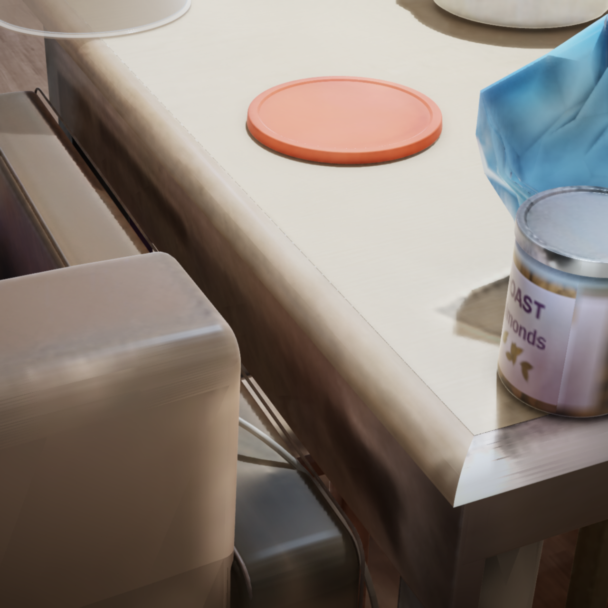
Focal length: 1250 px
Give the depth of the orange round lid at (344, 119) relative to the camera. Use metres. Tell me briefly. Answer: 0.999 meters.
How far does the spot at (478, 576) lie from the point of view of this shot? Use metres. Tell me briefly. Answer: I'd say 0.715 meters.
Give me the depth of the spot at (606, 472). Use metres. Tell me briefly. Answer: Somewhere near 0.717 meters.
